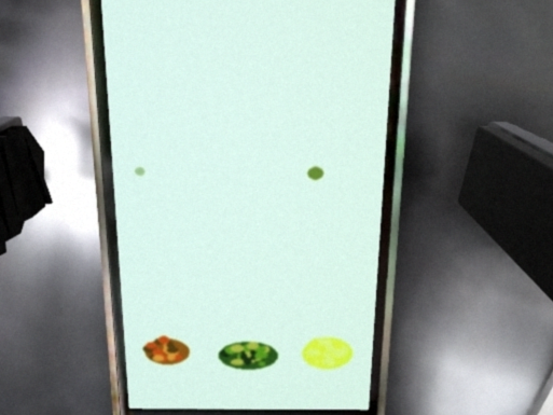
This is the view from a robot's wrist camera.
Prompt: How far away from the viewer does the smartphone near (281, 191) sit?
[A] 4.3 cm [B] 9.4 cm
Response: B

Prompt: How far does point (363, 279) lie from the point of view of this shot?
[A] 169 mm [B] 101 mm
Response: B

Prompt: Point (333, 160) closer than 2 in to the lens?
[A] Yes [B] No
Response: B

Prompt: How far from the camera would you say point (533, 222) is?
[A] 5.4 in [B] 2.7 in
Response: B

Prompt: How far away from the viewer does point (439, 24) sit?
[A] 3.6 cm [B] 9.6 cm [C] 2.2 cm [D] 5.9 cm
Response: B

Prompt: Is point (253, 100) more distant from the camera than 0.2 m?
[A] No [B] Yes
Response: A

